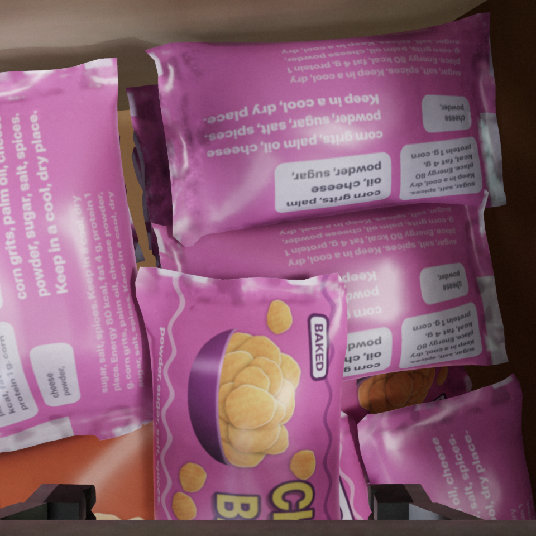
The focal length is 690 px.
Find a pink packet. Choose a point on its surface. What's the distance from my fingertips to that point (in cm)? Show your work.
Where the fingertips would meet: at (232, 508), depth ≈ 19.9 cm
Pink packet: at (235, 427), depth ≈ 21.9 cm
Ahead = object depth − fingertip depth = 21.9 − 19.9 = 2.0 cm
Right of the fingertips ≈ 0.0 cm
Down from the fingertips ≈ -1.9 cm
Total distance = √(ahead² + right² + down²) = √(2.0² + 0.0² + (-1.9)²) = 2.8 cm
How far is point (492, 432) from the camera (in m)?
0.276
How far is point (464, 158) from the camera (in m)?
0.264
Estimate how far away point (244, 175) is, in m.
0.245
